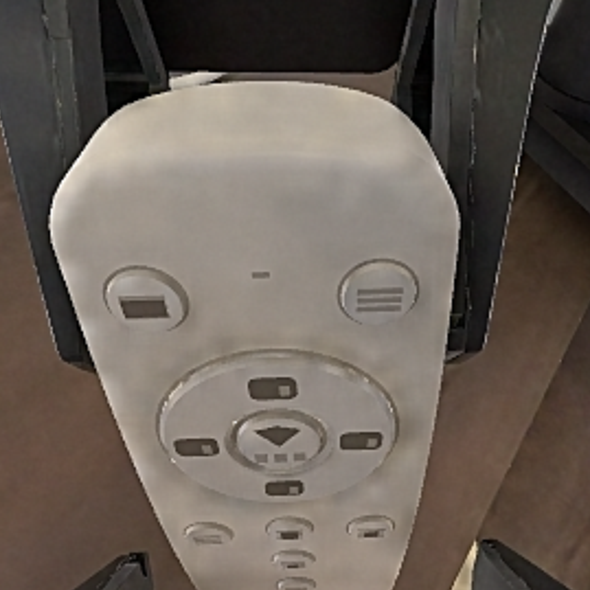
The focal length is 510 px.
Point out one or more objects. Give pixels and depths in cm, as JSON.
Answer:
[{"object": "small white remote control", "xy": [237, 424], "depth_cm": 6.0}]

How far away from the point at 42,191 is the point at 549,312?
0.260 m

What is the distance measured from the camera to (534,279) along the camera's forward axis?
0.278 metres

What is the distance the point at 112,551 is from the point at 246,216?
0.175 meters

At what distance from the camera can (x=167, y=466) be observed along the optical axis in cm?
6.6

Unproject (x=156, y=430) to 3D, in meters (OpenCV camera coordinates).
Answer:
(-0.017, 0.018, 0.061)

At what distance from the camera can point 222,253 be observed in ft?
0.152

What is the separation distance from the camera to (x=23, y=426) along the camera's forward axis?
204 millimetres

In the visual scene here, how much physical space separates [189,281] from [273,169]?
1.3 centimetres

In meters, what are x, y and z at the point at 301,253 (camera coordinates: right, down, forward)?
(0.001, -0.003, 0.046)

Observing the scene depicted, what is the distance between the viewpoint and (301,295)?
49 millimetres

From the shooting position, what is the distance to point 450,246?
0.150 feet

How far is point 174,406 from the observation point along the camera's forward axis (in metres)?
0.057

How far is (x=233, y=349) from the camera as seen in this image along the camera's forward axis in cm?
5.4
